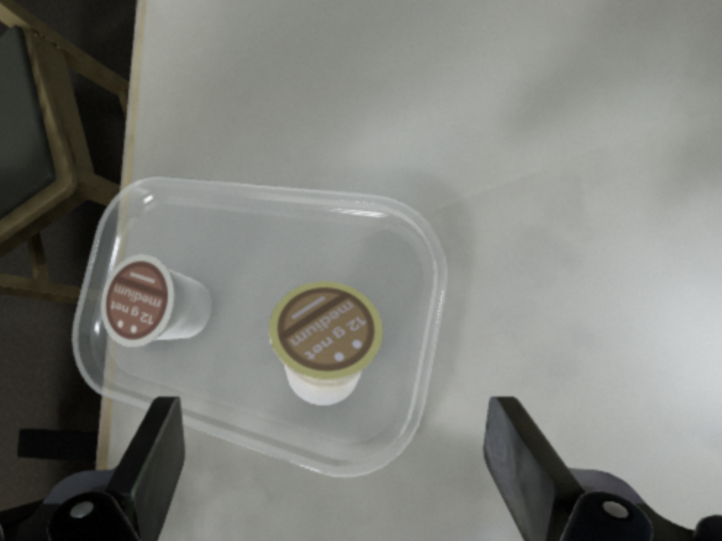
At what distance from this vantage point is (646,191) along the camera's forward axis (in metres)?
0.231

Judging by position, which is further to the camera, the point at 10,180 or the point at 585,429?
the point at 10,180

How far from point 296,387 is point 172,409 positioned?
109 mm

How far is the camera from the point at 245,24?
0.317 metres

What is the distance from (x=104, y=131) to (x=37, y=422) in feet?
2.874

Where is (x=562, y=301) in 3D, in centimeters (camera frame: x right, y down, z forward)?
(9.1, 1.4, 23.2)

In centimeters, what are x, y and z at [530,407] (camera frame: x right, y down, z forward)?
(7.6, 6.3, 22.7)

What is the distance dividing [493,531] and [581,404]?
7.0 centimetres

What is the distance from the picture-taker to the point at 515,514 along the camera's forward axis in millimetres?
118

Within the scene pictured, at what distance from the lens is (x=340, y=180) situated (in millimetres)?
276

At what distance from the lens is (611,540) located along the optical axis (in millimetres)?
86

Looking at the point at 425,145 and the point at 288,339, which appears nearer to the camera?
the point at 288,339

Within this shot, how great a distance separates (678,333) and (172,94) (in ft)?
1.065

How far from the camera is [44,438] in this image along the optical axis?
1.103m

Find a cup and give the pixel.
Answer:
(325, 341)

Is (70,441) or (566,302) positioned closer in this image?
(566,302)

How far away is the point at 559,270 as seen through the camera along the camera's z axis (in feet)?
0.771

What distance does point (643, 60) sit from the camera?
24.2 centimetres
